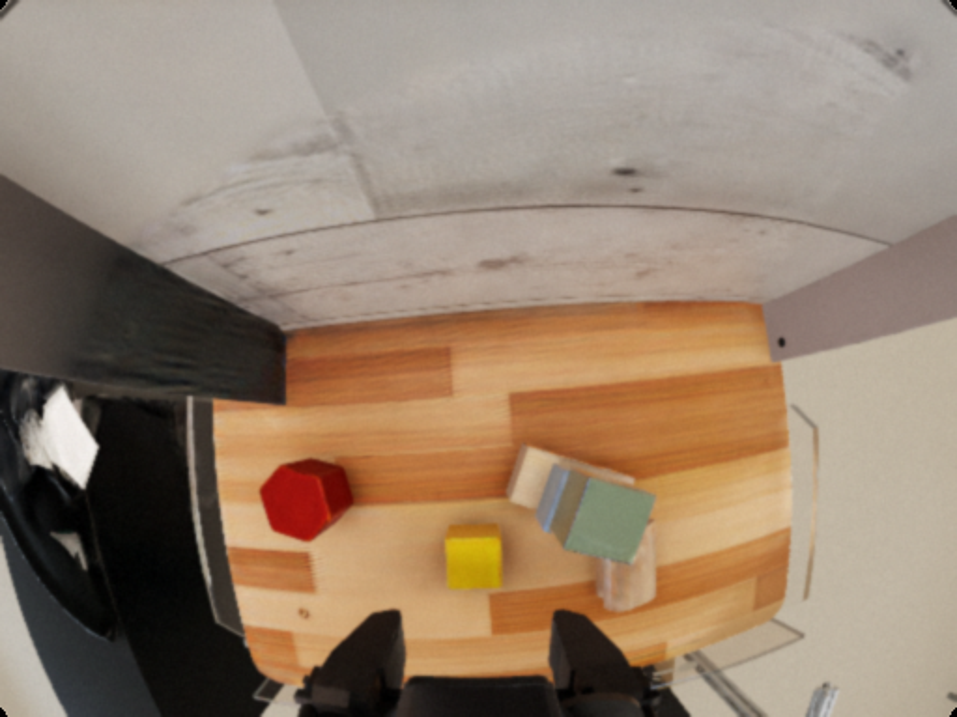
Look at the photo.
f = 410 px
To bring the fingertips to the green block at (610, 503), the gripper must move 0.05 m to the right, 0.05 m up and 0.01 m forward.
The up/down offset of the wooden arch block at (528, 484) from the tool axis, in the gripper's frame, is 0.04 m up.
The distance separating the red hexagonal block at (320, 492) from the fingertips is 0.10 m.
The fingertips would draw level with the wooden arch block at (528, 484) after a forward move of 0.07 m.
